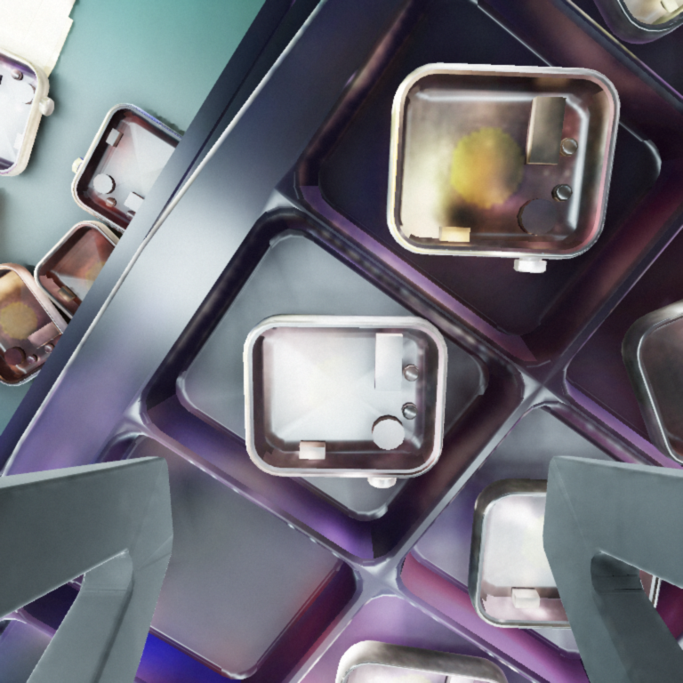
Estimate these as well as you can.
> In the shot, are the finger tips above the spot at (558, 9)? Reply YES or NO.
NO.
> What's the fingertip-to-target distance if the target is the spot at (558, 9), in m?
0.096 metres.
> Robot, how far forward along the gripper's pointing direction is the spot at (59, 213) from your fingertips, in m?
Still 0.162 metres.
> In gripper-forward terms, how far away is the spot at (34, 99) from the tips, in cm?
Still 15.1 centimetres.
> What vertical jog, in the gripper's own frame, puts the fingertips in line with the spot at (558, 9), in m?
It's 0.077 metres up in the gripper's frame.
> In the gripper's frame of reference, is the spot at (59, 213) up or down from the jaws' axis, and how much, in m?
Shift 0.039 metres up.
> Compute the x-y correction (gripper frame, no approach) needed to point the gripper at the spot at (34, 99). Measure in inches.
Move 4.7 inches left and 3.2 inches up.
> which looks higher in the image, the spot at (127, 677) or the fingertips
In the image, the fingertips appear higher than the spot at (127, 677).
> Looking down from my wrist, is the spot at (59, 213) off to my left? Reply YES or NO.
YES
